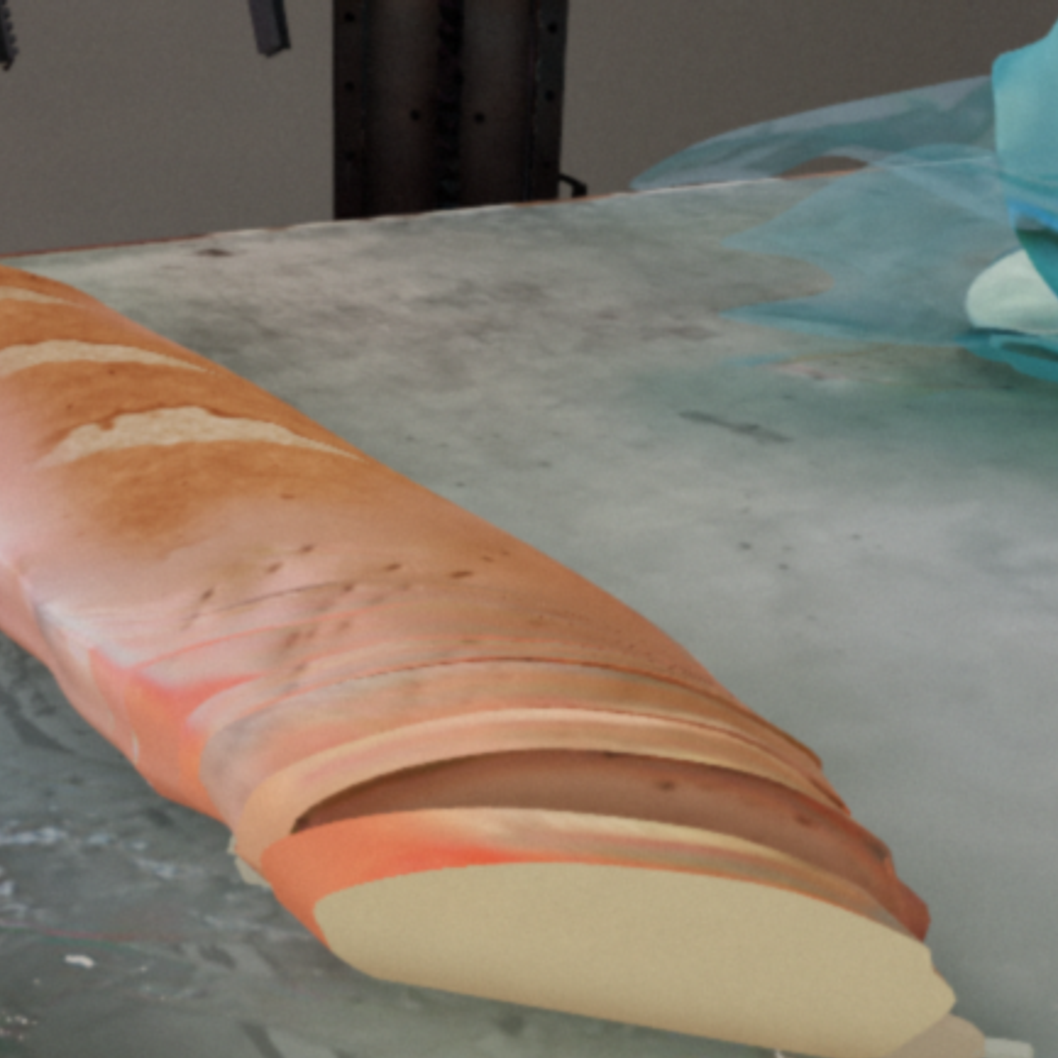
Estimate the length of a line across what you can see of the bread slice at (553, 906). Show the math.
Real size ≈ 13.5 cm
Endpoints: (261, 854), (940, 975)
Size in the image = √((940 - 261)² + (975 - 854)²) = 690 px
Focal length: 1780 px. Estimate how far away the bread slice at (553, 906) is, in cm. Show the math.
Depth = focal length · real size / size in the image = 1780 · 13.5 / 690 = 34.8 cm
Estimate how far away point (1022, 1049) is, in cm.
34.6
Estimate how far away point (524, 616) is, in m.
0.383
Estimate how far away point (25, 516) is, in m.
0.470
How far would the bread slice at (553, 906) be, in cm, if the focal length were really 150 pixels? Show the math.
Depth = focal length · real size / size in the image = 150 · 13.5 / 690 = 2.9 cm
